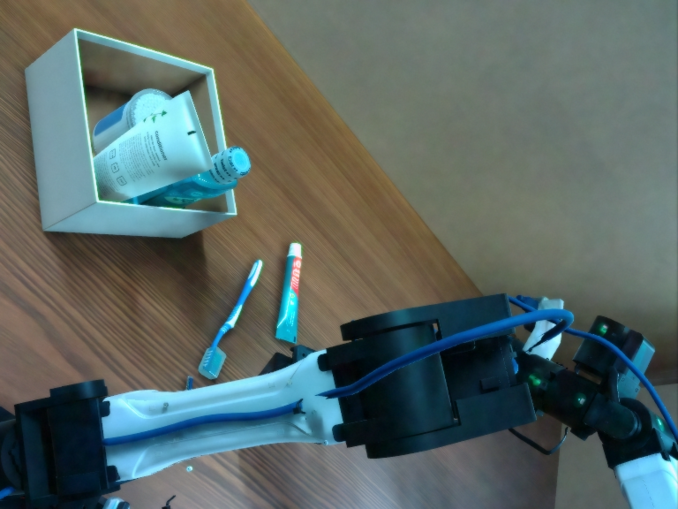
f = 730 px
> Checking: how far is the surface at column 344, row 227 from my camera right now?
about 1176mm
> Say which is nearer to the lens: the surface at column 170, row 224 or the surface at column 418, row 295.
the surface at column 170, row 224
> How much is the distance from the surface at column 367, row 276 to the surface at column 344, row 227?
about 88mm
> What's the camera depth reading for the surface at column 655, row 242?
about 1254mm
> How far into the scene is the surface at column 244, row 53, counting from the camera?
about 1095mm
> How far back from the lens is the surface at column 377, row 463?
about 1089mm
